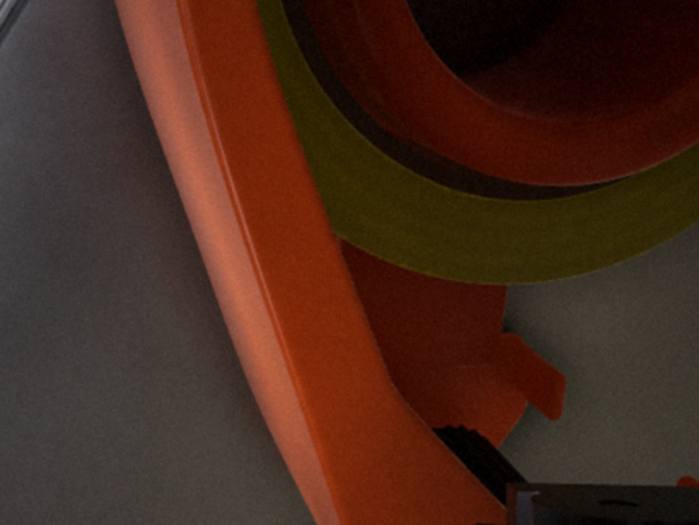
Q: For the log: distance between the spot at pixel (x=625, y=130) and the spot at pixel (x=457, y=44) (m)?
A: 0.050 metres.
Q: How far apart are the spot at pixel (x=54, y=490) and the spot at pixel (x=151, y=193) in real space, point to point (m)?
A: 0.057 metres.
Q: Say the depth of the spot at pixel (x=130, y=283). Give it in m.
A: 0.168 metres.
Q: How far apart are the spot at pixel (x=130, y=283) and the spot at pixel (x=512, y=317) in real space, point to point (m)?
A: 0.074 metres.
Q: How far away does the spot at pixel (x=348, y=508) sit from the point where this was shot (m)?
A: 0.107 metres.
